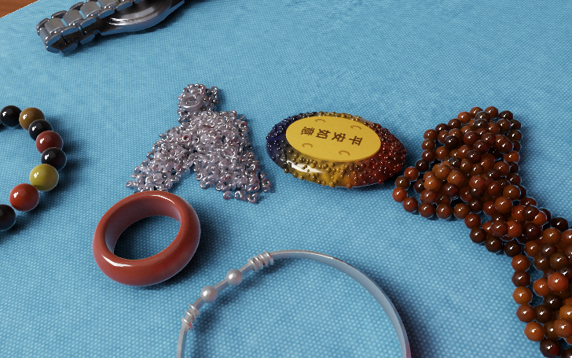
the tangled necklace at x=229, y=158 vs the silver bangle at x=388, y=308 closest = silver bangle
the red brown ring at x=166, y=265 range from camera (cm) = 13.8
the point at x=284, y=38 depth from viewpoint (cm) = 21.3
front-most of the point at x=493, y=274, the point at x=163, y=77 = point at x=493, y=274
